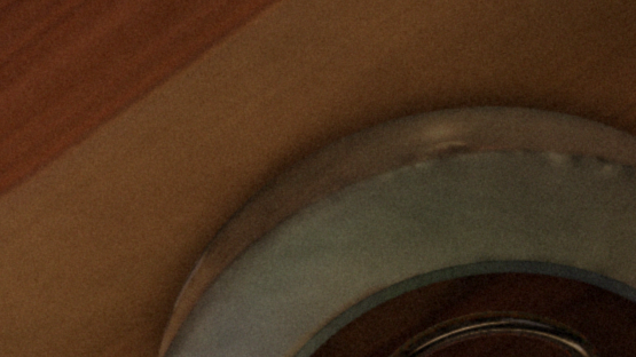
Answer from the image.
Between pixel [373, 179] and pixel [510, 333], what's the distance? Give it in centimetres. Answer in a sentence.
The actual distance between pixel [373, 179] and pixel [510, 333] is close to 2.9 centimetres.

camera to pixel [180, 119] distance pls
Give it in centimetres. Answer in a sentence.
From where the picture was taken, pixel [180, 119] is about 17.9 centimetres away.

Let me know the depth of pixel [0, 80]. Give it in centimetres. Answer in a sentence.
The distance between the lens and pixel [0, 80] is 17.7 centimetres.

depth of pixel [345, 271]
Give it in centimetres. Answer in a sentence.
Measured from the camera, pixel [345, 271] is 16.1 centimetres away.

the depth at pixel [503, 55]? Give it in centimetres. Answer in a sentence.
From the viewpoint of this photo, pixel [503, 55] is 17.6 centimetres away.

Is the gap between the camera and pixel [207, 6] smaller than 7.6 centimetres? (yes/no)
No

